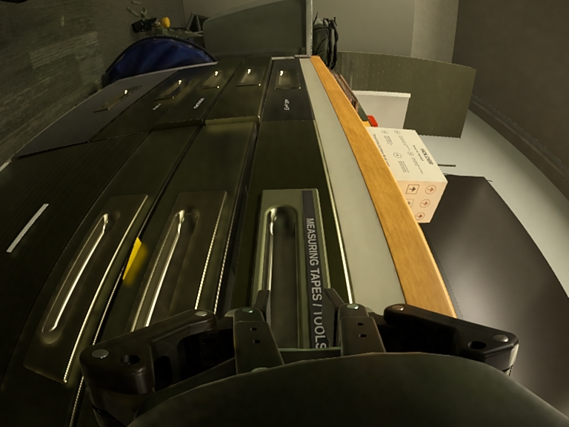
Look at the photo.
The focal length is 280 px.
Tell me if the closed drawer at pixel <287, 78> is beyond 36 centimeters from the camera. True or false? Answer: true
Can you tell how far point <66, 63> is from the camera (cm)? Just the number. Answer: 75.2
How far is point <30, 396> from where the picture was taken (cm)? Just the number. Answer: 11.1
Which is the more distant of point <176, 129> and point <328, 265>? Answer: point <176, 129>
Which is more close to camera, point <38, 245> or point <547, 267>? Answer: point <38, 245>
